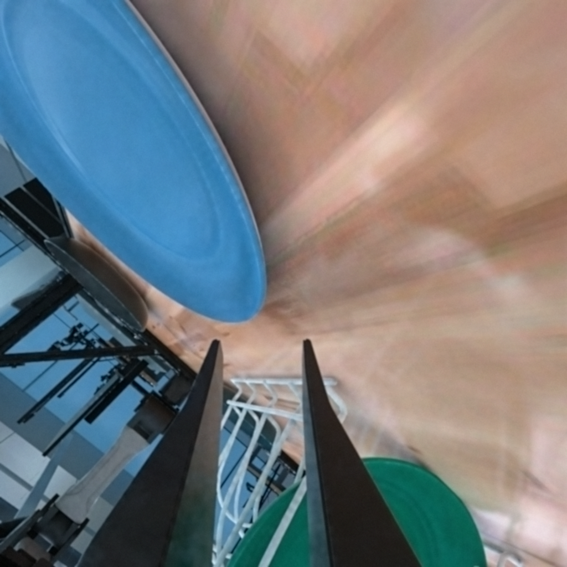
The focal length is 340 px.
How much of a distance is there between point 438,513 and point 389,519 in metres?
0.298

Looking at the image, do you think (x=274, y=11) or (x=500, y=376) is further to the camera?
(x=500, y=376)

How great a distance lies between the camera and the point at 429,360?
0.569 feet

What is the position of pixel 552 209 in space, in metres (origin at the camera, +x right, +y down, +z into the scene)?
(0.072, -0.020, 0.089)

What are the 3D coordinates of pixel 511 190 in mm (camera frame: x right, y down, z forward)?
(63, -26, 92)

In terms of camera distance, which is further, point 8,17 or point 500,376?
point 8,17

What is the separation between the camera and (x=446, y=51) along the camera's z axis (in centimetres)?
7.9

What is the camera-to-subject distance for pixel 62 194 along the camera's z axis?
30.1 cm

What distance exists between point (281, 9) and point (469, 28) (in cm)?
5.1

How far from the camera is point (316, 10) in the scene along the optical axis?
0.090 m

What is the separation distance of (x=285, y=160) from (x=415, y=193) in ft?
0.174

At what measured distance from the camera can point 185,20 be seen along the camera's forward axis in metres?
0.117

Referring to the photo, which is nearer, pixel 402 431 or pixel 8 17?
pixel 8 17

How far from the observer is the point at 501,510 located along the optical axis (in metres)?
0.257

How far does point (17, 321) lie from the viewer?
649 millimetres

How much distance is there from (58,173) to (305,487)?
0.322 meters

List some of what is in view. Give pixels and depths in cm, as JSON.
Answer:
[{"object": "white wire dish rack", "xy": [294, 416], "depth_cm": 31.0}, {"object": "black plate", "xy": [111, 283], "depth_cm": 45.2}]

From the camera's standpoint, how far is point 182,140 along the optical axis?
159mm
